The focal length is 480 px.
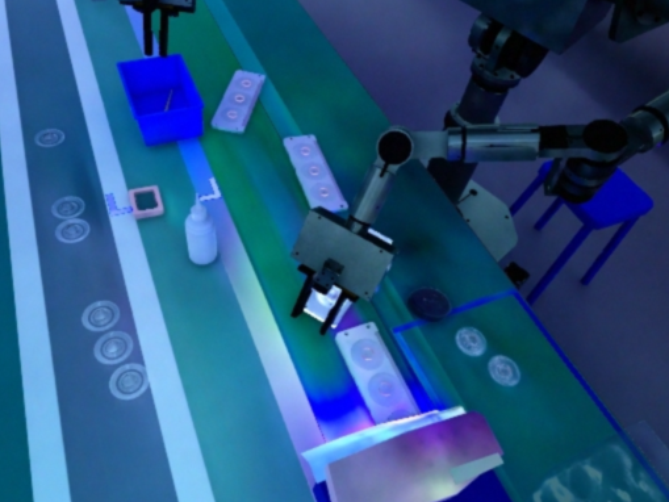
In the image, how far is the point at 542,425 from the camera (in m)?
0.76

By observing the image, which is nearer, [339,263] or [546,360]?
[339,263]

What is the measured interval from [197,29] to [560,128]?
1.01 metres

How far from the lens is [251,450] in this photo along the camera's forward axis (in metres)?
0.67

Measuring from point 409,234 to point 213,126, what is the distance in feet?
1.60

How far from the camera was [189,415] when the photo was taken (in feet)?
2.22

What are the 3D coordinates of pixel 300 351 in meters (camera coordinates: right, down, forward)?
(-0.055, 0.160, 0.765)

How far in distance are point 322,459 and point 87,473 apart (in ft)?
1.00

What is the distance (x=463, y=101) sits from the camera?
4.077 ft

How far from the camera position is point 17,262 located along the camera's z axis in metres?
0.78

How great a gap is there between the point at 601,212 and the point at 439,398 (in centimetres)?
109.5

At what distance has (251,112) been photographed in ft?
3.63

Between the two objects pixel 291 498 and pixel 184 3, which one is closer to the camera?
pixel 291 498

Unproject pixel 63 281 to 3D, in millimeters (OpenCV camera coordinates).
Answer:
(-442, 50, 774)

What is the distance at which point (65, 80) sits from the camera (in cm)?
107.6

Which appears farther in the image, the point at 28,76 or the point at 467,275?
the point at 28,76

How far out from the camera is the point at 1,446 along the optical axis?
61.8 cm
